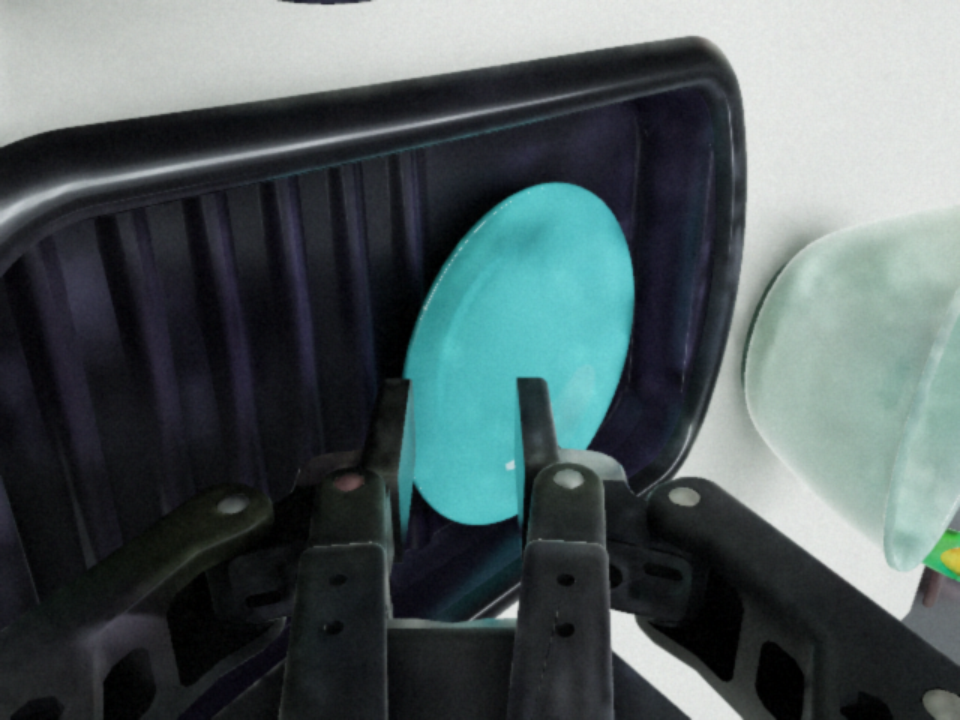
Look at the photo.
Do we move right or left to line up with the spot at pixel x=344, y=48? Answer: Left.
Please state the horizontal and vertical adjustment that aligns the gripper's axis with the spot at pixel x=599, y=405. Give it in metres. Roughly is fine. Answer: 0.04 metres to the right; 0.04 metres down.
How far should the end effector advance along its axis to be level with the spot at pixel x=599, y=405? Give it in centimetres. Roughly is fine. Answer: 8 centimetres.
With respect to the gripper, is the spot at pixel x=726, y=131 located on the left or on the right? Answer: Right.
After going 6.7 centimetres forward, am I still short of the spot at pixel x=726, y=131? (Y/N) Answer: Y.
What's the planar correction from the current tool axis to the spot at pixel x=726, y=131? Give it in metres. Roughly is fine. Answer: 0.08 metres to the right; 0.04 metres up.
